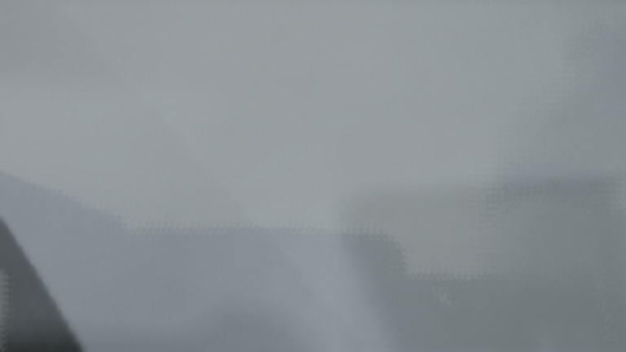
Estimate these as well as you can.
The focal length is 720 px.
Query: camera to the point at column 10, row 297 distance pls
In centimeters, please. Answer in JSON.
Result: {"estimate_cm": 6.5}
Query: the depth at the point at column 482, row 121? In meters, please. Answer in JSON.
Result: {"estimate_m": 0.065}
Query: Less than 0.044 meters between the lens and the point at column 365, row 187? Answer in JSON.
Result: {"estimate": false}
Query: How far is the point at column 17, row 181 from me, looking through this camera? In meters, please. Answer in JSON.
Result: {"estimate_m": 0.065}
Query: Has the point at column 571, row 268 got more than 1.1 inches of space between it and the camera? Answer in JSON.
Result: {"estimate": true}
